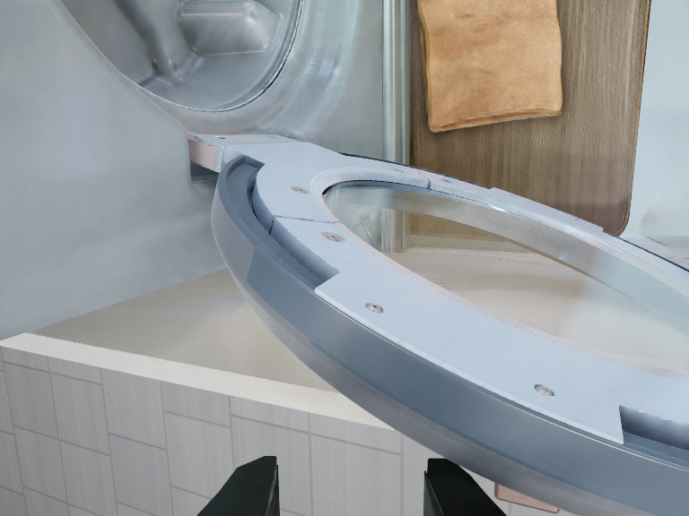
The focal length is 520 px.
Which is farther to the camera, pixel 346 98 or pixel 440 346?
pixel 346 98

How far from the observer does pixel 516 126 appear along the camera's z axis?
402 millimetres

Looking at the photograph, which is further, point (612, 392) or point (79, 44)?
point (79, 44)

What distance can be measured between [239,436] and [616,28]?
1.684 meters

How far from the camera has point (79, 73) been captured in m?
0.165

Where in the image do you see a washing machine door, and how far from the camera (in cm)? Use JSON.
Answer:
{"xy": [362, 286], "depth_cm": 12.7}

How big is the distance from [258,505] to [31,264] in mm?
100

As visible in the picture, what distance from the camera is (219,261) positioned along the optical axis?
0.236 m

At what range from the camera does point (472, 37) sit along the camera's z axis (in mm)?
392

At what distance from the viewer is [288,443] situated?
167.6cm

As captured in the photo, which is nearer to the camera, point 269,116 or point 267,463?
point 267,463

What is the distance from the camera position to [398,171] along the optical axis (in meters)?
0.285

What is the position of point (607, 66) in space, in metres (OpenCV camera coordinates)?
(0.187, -0.136, 0.369)

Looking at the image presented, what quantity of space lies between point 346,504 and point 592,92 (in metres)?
1.543

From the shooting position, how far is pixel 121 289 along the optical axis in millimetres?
187

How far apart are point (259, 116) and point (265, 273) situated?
0.194m

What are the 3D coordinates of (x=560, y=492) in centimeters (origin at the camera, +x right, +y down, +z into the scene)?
(4.3, 4.7, 10.4)

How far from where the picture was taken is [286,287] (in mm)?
124
